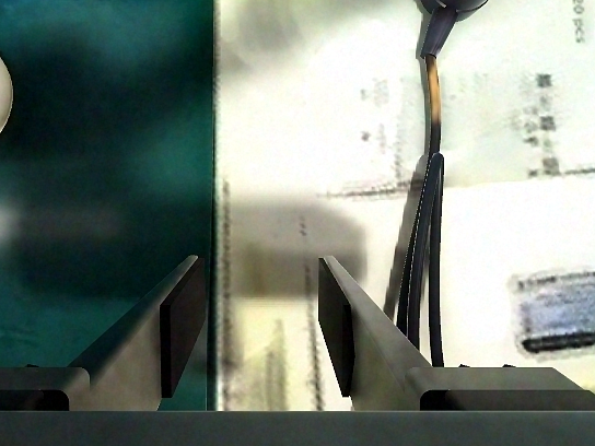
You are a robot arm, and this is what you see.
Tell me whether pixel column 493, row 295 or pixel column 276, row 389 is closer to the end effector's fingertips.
pixel column 276, row 389

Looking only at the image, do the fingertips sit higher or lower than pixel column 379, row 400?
higher

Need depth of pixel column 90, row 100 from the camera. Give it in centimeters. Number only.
18.4

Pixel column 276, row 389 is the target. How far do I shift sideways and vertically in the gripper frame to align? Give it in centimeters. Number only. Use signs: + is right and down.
(0.7, 6.2)

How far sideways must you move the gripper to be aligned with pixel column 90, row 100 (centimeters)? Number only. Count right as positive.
-9.5

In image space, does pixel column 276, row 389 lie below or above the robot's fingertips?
below

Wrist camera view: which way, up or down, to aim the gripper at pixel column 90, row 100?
up

